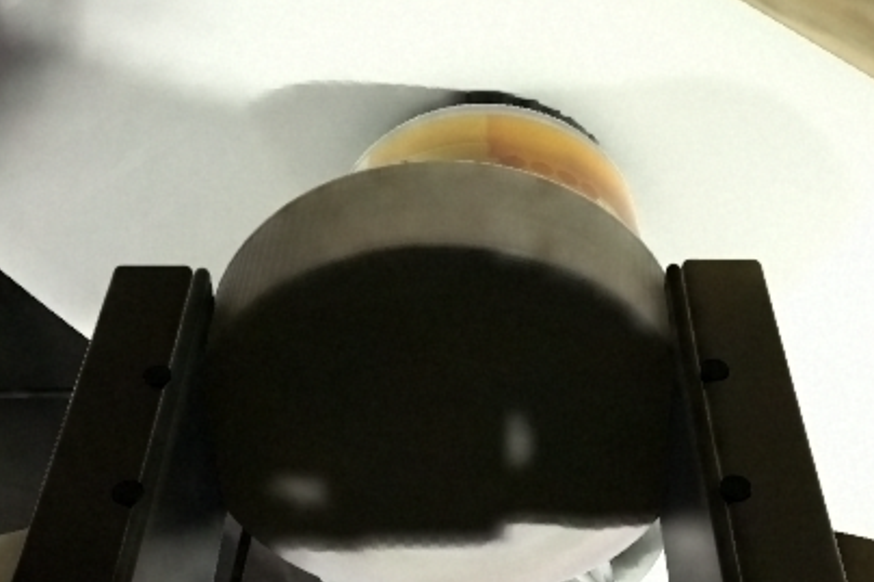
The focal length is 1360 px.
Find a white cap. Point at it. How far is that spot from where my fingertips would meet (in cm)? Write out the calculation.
Where the fingertips would meet: at (445, 349), depth ≈ 11.3 cm
White cap: at (531, 358), depth ≈ 10.1 cm
Ahead = object depth - fingertip depth = 10.1 - 11.3 = -1.2 cm
Right of the fingertips ≈ 0.7 cm
Down from the fingertips ≈ 0.0 cm
Distance = √(ahead² + right² + down²) = √((-1.2)² + 0.7² + 0.0²) = 1.4 cm
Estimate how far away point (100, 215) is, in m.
0.251
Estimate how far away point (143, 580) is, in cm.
8.5
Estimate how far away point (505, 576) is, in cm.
11.7
